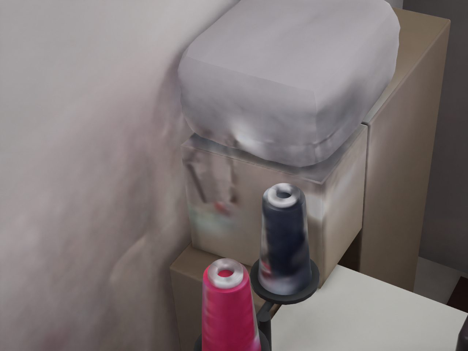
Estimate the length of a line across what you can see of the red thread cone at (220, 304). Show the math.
Real size ≈ 5.1 cm
Edge pixels: (202, 304), (254, 304)
Size in the image = 254 − 202 = 52 px
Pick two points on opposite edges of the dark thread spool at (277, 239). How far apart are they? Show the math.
Real size ≈ 5.2 cm
Edge pixels: (260, 239), (308, 239)
Size in the image = 308 − 260 = 48 px
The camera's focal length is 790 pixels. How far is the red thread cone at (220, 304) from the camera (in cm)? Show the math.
Depth = focal length × real size ÷ size in the image = 790 × 5.1 ÷ 52 = 77.5 cm
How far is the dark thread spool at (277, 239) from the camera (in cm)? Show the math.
Depth = focal length × real size ÷ size in the image = 790 × 5.2 ÷ 48 = 85.6 cm
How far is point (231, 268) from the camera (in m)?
0.758
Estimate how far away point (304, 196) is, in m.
0.830
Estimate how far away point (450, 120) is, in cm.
181.3
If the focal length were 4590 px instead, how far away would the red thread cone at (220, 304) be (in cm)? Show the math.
Depth = focal length × real size ÷ size in the image = 4590 × 5.1 ÷ 52 = 450.2 cm
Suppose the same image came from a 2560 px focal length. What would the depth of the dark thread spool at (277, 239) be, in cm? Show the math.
Depth = focal length × real size ÷ size in the image = 2560 × 5.2 ÷ 48 = 277.3 cm
